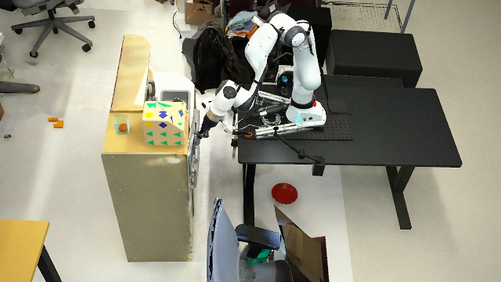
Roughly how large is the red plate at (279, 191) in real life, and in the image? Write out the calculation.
True size: about 17.1 cm
Opposite edges: (271, 193), (297, 193)
Apparent size = 297 - 271 = 26 px
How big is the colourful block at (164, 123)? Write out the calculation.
True size: about 19.5 cm
Opposite edges: (142, 122), (186, 124)
Apparent size = sqrt((186 - 142)^2 + (124 - 122)^2) = 44 px
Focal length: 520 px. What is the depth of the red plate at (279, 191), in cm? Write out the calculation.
Distance = focal length * true size / apparent size = 520 * 17.1 / 26 = 342.0 cm
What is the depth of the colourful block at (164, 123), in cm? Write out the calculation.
Distance = focal length * true size / apparent size = 520 * 19.5 / 44 = 230.5 cm
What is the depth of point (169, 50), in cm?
437.3
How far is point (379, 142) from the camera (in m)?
2.898
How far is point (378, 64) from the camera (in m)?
3.928
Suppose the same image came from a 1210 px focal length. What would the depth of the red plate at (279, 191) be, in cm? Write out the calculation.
Distance = focal length * true size / apparent size = 1210 * 17.1 / 26 = 795.8 cm
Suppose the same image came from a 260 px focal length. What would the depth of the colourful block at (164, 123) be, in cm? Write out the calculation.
Distance = focal length * true size / apparent size = 260 * 19.5 / 44 = 115.2 cm
